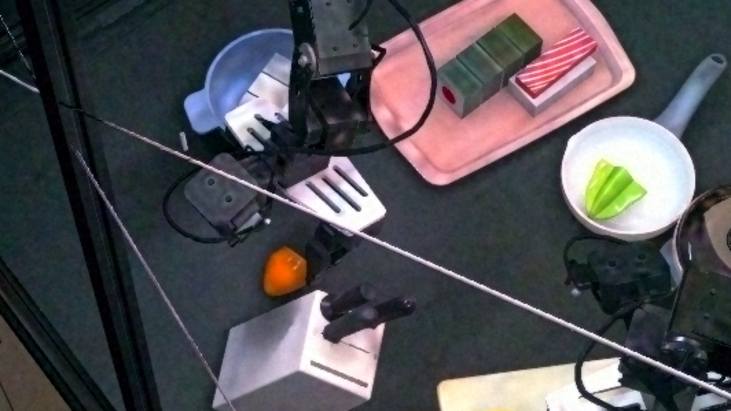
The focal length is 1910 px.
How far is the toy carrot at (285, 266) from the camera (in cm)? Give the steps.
Actual span ~ 4.0 cm
Edge pixels: (285, 246), (285, 293)
Span in pixels = 293 - 246 = 47 px
Depth = focal length * actual span / span in pixels = 1910 * 4.0 / 47 = 162.6 cm
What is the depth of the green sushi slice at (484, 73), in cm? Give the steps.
Actual span ~ 5.0 cm
Edge pixels: (469, 45), (495, 93)
Span in pixels = sqrt((495 - 469)**2 + (93 - 45)**2) = 55 px
Depth = focal length * actual span / span in pixels = 1910 * 5.0 / 55 = 173.6 cm
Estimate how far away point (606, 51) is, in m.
1.712
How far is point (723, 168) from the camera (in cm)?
167.3
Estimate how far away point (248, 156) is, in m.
1.507
